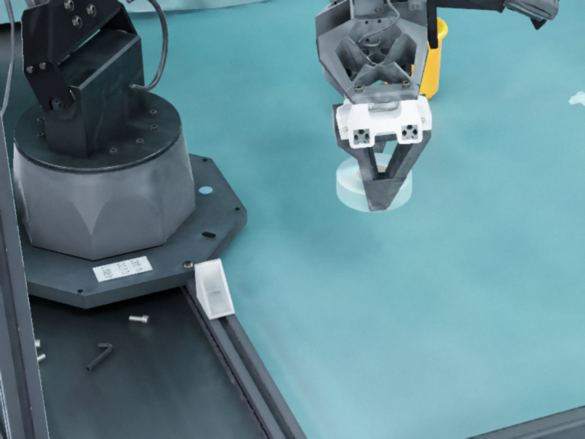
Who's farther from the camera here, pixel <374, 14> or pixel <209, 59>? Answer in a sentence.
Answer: Pixel <209, 59> is more distant.
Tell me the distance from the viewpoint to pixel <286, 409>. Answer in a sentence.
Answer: That's 37.5 inches.
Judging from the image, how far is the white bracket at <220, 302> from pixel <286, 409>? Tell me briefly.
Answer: Roughly 4.7 inches.
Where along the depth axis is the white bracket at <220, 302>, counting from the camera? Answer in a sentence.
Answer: It's 41.0 inches away.
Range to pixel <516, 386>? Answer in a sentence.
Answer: The depth is 39.1 inches.
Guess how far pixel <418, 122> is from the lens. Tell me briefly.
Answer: Looks like 35.9 inches.
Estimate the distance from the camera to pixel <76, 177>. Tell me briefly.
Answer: About 41.3 inches.
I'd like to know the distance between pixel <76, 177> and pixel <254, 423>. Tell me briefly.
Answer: Just about 8.7 inches.
